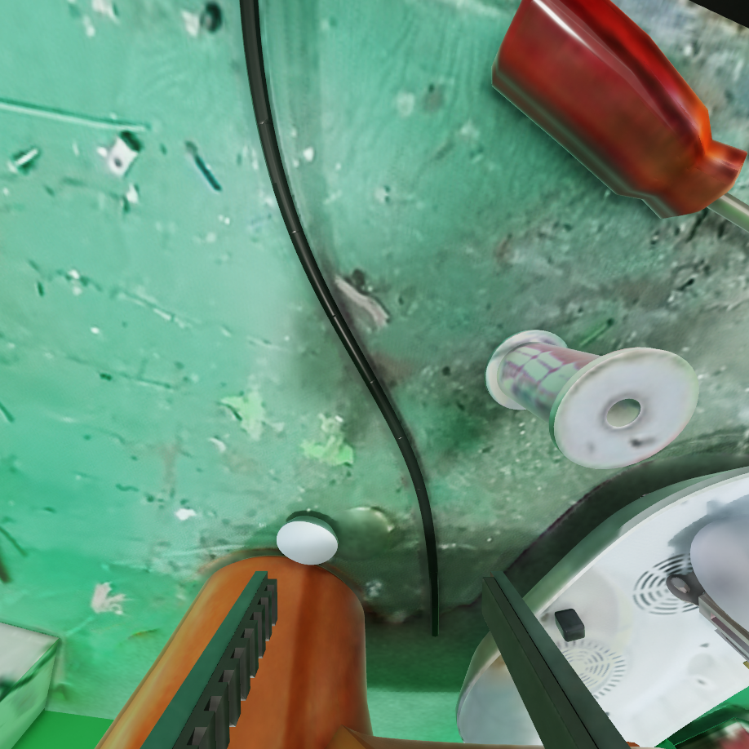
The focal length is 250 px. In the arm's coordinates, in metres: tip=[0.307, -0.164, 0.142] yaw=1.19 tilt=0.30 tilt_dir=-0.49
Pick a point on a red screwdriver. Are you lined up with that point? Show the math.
Red screwdriver: at (554, 55)
Where the gripper would land: (379, 446)
Gap right in the image: about 0.051 m
Gap up in the image: about 0.152 m
Image right, in the arm's axes = (cos(yaw), sin(yaw)) = (cos(1.19), sin(1.19)) = (0.372, 0.928)
Image up, in the arm's axes = (-sin(yaw), cos(yaw)) = (-0.928, 0.372)
Move = gap right * image right + gap up * image up = 0.051 * (0.372, 0.928) + 0.152 * (-0.928, 0.372) = (-0.122, 0.104) m
Target = tip + move = (0.307, -0.164) + (-0.122, 0.104) = (0.185, -0.060) m
Length of the move = sqrt((-0.122)^2 + 0.104^2) = 0.160 m
Lined up (within 0.02 m)? 0.160 >= 0.02, so no
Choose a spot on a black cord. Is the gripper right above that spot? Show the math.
Black cord: at (252, 4)
Where the gripper would land: (379, 446)
Gap right in the image: about -0.045 m
Gap up in the image: about 0.177 m
Image right, in the arm's axes = (cos(yaw), sin(yaw)) = (cos(1.19), sin(1.19)) = (0.372, 0.928)
Image up, in the arm's axes = (-sin(yaw), cos(yaw)) = (-0.928, 0.372)
Move = gap right * image right + gap up * image up = -0.045 * (0.372, 0.928) + 0.177 * (-0.928, 0.372) = (-0.181, 0.024) m
Target = tip + move = (0.307, -0.164) + (-0.181, 0.024) = (0.126, -0.140) m
Length of the move = sqrt((-0.181)^2 + 0.024^2) = 0.183 m
Lined up (within 0.02 m)? 0.183 >= 0.02, so no
